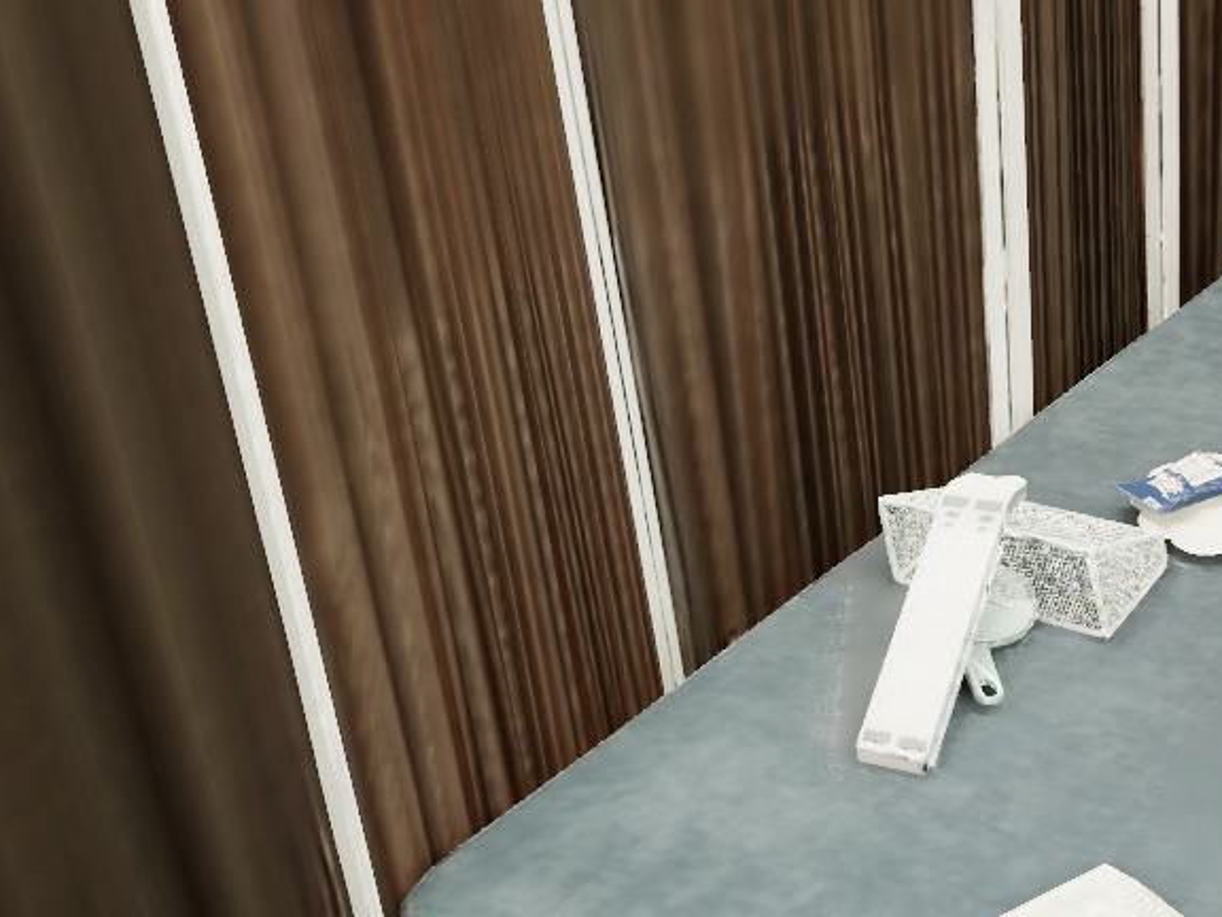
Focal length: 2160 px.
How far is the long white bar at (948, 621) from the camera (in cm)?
166.2
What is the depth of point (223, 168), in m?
1.208
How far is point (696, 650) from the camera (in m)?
1.867
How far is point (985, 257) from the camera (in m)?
2.007
